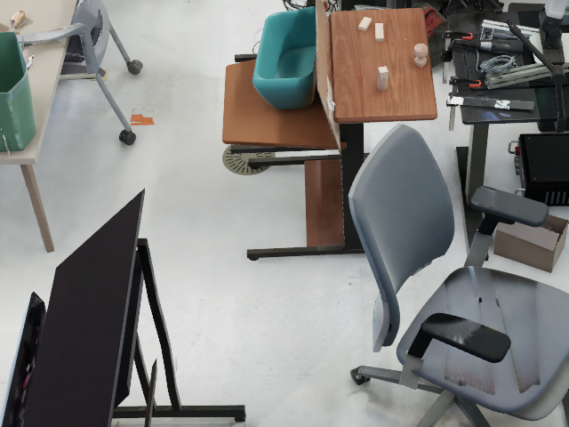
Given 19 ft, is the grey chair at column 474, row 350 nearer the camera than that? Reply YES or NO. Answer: YES
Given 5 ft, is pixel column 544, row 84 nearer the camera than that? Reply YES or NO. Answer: NO
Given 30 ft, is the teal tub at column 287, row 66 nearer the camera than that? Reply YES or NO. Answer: YES
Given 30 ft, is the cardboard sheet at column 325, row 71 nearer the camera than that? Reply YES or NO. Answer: YES
